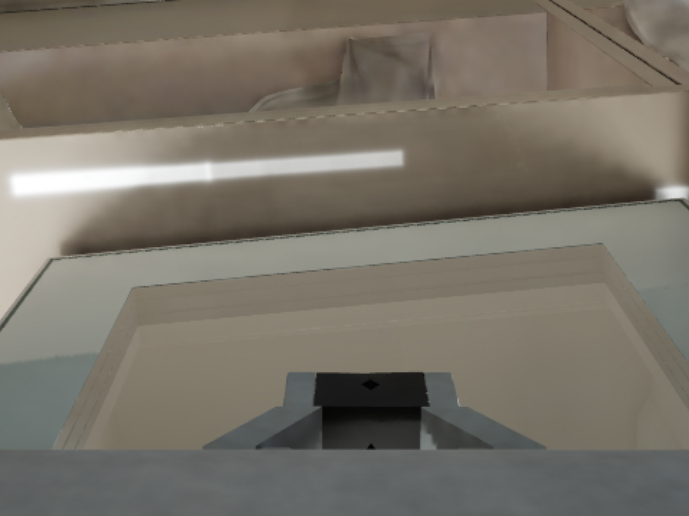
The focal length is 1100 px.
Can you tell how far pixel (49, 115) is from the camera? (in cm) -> Maybe 113.8 cm.
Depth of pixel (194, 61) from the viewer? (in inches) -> Roughly 44.0 in from the viewpoint.
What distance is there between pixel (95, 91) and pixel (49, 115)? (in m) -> Roughly 0.056 m in a straight line.
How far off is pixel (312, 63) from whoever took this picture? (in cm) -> That's 112.0 cm.
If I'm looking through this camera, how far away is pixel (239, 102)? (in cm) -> It's roughly 113.3 cm from the lens.
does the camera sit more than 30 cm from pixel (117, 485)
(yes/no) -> No.
